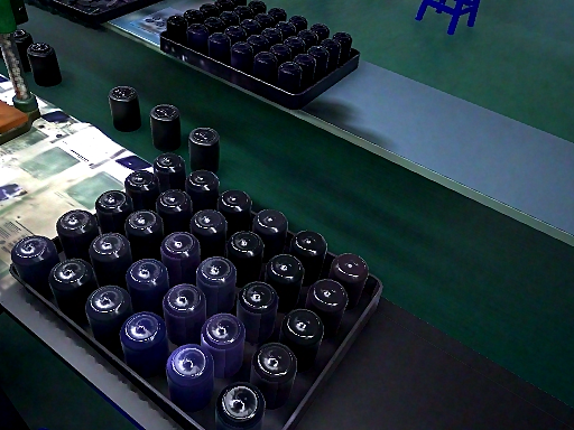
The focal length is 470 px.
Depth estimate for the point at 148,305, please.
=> 68.5 centimetres.
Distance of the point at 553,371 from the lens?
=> 75.8 centimetres.
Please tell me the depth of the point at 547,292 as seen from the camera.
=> 87.7 centimetres.
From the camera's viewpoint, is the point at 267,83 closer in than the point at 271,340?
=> No.
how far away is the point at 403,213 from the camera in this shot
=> 99.3 centimetres.
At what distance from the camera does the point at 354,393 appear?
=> 67.2 centimetres.
